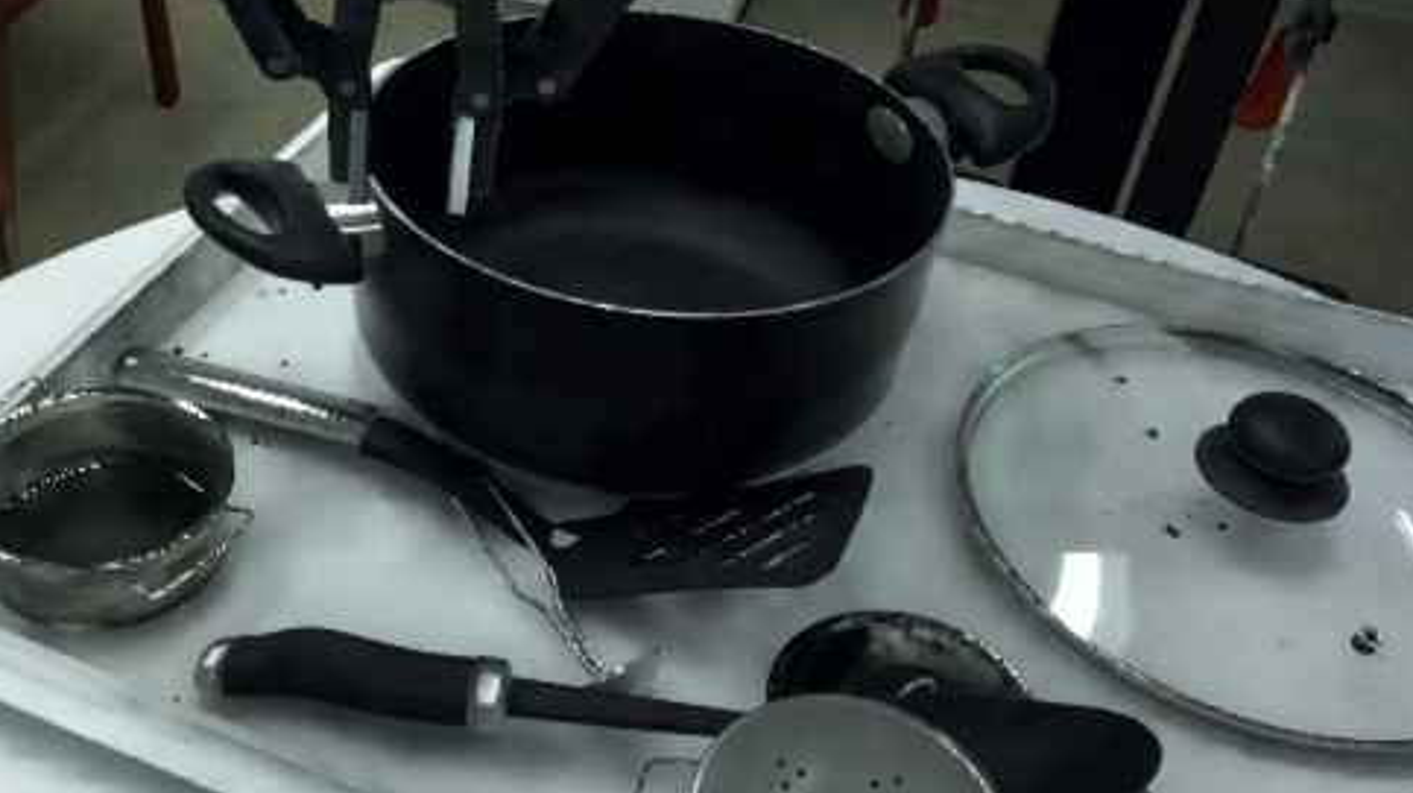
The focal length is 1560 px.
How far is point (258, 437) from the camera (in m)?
0.635
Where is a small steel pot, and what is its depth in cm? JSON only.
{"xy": [39, 501], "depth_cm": 59.6}
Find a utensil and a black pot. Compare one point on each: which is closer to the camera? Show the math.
Utensil: at (393, 443), depth ≈ 60.6 cm
Black pot: at (729, 194), depth ≈ 77.3 cm
Compare the depths: 60.6 < 77.3
Closer to the camera: utensil
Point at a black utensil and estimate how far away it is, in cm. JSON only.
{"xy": [484, 700], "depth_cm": 50.9}
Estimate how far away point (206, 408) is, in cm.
64.7
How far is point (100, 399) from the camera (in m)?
0.595
